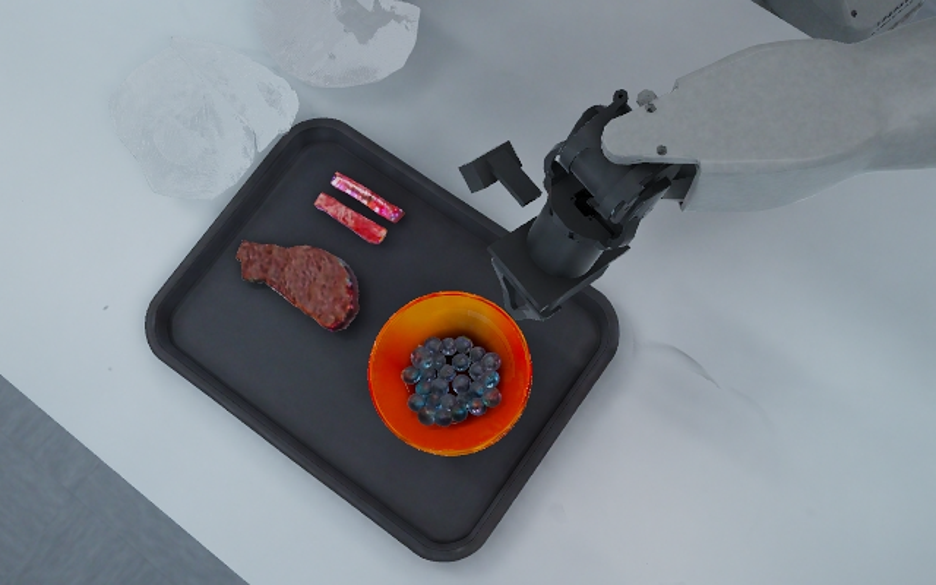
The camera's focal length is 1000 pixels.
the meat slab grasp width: 2.4 inches.
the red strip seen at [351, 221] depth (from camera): 41.0 inches.
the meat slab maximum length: 5.7 inches.
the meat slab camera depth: 40.7 inches.
